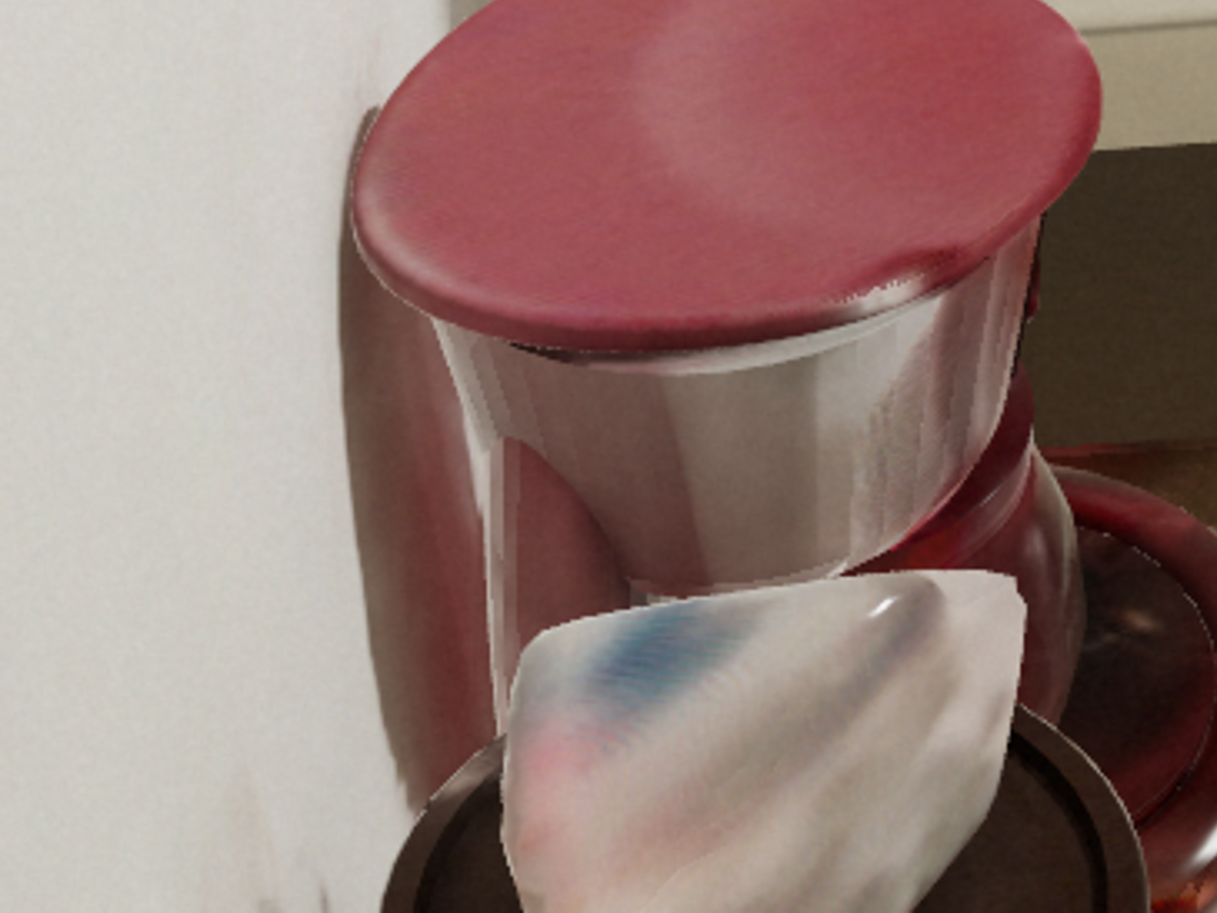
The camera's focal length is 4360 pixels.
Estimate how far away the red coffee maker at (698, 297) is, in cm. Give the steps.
True size: about 15.5 cm
Edge pixels: (450, 369), (1062, 192)
Apparent size = sqrt((1062 - 450)^2 + (369 - 192)^2) = 637 px
Distance from the camera = focal length * true size / apparent size = 4360 * 15.5 / 637 = 106.1 cm
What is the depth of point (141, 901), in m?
0.817
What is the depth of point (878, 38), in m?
1.090
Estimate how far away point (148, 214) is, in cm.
86.1
